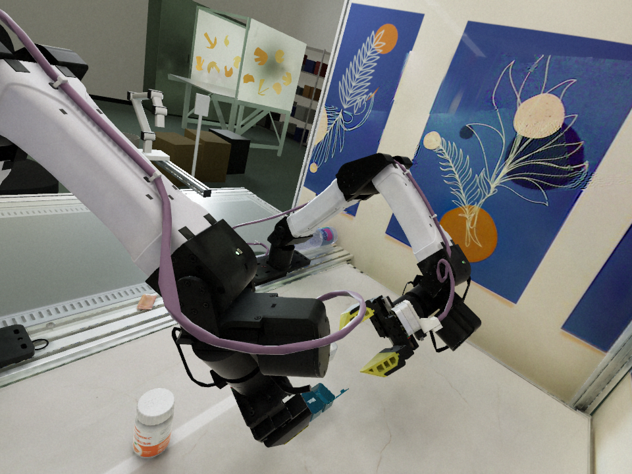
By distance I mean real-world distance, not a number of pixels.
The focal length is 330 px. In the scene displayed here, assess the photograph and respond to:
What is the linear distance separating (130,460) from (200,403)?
0.355 feet

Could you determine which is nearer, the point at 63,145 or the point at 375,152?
the point at 63,145

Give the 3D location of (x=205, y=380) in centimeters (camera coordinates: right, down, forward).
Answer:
(-17.9, 23.7, 57.0)

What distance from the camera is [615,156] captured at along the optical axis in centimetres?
65.8

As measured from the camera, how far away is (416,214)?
0.575 m

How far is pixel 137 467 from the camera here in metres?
0.436

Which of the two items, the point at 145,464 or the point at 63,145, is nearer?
the point at 63,145

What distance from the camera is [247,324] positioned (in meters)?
0.299

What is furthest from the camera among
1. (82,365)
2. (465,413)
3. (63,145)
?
(465,413)

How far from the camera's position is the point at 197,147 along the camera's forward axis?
1.786 metres

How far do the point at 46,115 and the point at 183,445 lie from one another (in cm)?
42.6

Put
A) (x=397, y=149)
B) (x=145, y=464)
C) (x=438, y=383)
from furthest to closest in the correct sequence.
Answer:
(x=397, y=149)
(x=438, y=383)
(x=145, y=464)

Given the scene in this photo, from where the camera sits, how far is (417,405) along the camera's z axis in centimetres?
62.5

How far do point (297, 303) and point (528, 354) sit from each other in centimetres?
80.0

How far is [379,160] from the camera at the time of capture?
0.597 metres

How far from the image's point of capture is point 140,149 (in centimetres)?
138.7

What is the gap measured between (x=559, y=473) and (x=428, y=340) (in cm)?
33.9

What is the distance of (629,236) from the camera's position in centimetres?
66.0

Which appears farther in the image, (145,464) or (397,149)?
(397,149)

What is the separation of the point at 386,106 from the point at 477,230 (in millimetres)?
452

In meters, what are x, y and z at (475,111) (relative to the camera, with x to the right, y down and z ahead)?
(0.413, -0.323, 0.826)

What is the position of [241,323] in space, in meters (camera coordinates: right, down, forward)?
(-0.064, 0.076, 0.300)

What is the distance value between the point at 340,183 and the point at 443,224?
409 mm
